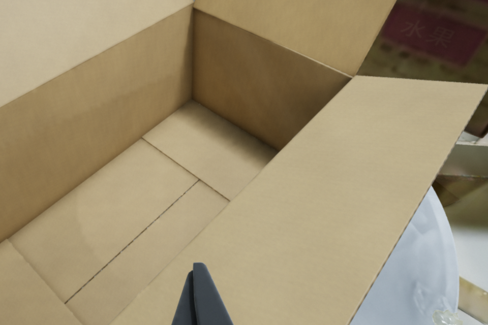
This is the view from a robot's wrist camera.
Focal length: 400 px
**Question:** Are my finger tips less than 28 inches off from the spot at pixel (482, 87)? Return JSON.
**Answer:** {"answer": true}

